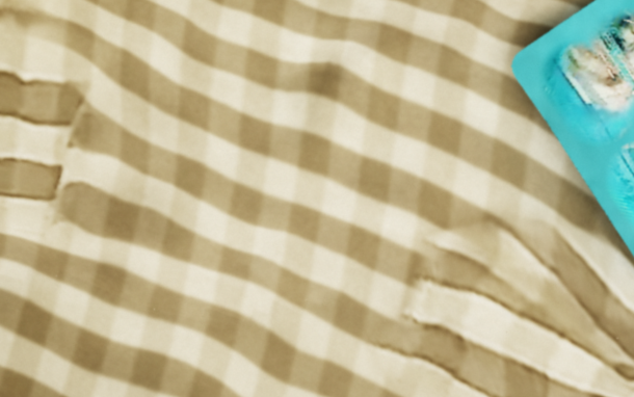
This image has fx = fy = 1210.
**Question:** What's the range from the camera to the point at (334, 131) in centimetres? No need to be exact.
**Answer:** 32 centimeters.

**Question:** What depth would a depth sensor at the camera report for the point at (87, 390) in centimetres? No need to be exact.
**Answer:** 32 centimeters.

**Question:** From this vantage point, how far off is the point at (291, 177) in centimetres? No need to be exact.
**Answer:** 32 centimeters.

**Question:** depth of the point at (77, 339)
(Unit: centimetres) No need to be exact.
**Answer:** 32 centimeters.

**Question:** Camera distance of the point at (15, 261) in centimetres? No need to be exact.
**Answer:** 32 centimeters.

